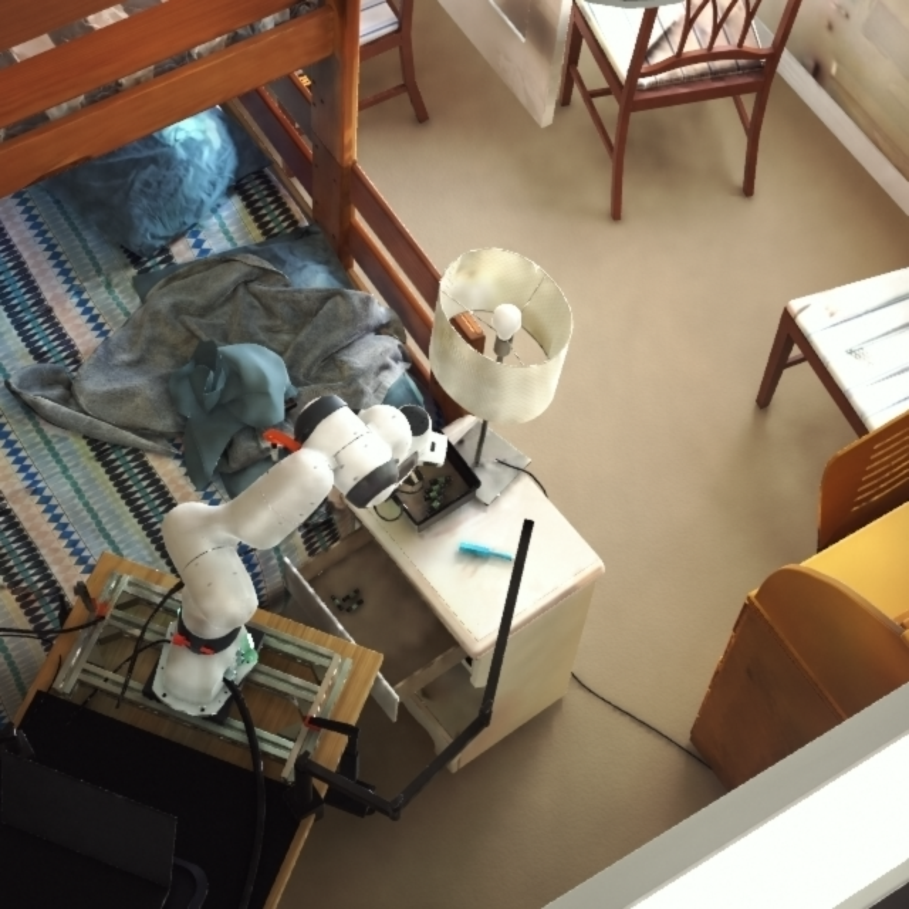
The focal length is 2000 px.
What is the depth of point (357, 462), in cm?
354.0
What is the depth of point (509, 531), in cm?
428.1
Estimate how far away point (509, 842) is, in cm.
465.0
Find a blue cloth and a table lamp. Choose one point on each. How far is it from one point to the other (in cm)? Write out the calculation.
Blue cloth: pixel (212, 391), depth: about 436.9 cm
Table lamp: pixel (502, 281), depth: about 398.5 cm
Offset across the image: about 65.7 cm
Depth offset = 436.9 - 398.5 = 38.4 cm
Straight-line distance = sqrt(offset across the image^2 + depth offset^2) = sqrt(65.7^2 + 38.4^2) = 76.1 cm
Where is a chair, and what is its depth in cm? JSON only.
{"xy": [646, 58], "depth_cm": 531.1}
